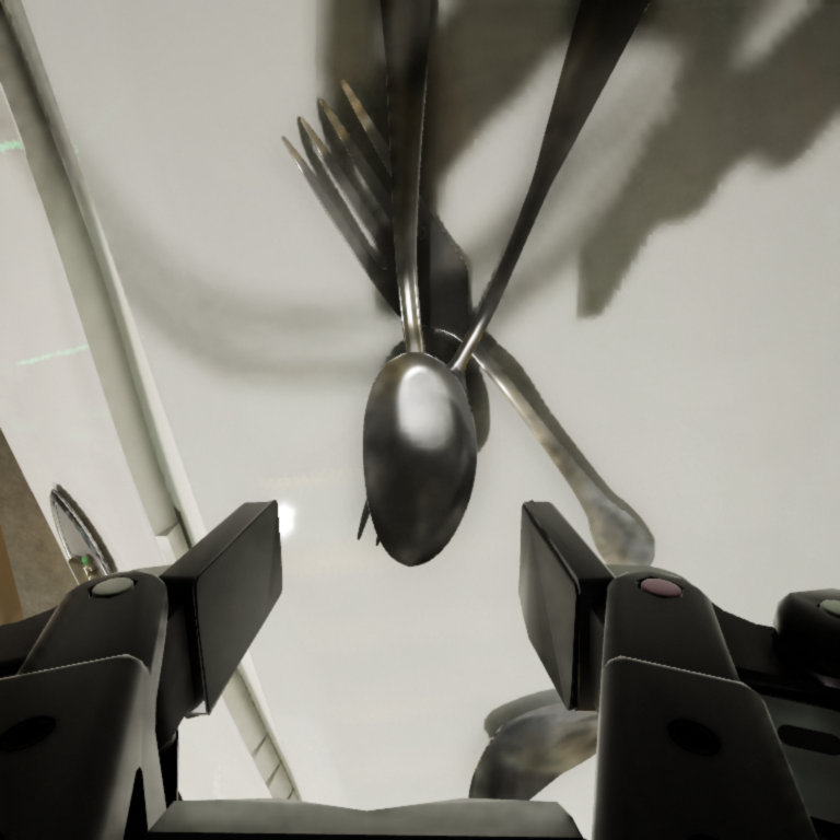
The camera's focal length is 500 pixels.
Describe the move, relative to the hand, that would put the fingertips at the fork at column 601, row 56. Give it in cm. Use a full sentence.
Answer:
To land the fingertips on the fork at column 601, row 56, translate the gripper 5.0 cm right, 11.4 cm up and 3.3 cm forward.
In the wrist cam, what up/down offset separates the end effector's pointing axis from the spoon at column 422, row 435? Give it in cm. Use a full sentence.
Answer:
Relative to where the jaws point in the wrist view, the spoon at column 422, row 435 is 1.3 cm up.
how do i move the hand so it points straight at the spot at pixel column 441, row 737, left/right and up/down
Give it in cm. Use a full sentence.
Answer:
Depth aside, aligning with the spot at pixel column 441, row 737 needs a move of 1.4 cm right and 12.8 cm down.
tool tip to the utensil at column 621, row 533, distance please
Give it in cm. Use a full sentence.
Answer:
Measured at the fingertips, my distance to the utensil at column 621, row 533 is 10.3 cm.
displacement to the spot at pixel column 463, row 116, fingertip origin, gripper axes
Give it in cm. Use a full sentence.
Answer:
Reaching the spot at pixel column 463, row 116 means the fingers travel 1.6 cm right, 10.3 cm up and 4.0 cm forward.
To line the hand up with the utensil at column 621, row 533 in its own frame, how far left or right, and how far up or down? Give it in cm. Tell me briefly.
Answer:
Move the gripper 7.7 cm right and 2.4 cm down.
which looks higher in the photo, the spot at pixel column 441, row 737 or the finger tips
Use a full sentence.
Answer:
The finger tips are higher in the photo.
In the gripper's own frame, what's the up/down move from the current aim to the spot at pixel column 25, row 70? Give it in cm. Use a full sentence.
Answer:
To bring the jaws onto the spot at pixel column 25, row 70 vertically in the wrist view, the gripper should travel 12.4 cm up.
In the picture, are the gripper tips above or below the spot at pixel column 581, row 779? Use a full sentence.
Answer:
The gripper tips appear above the spot at pixel column 581, row 779 in the picture.
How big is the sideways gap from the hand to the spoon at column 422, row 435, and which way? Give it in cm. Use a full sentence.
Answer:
For the fingers to line up with the spoon at column 422, row 435, the hand should shift 0.6 cm right.
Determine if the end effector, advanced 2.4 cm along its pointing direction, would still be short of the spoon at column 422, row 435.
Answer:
yes
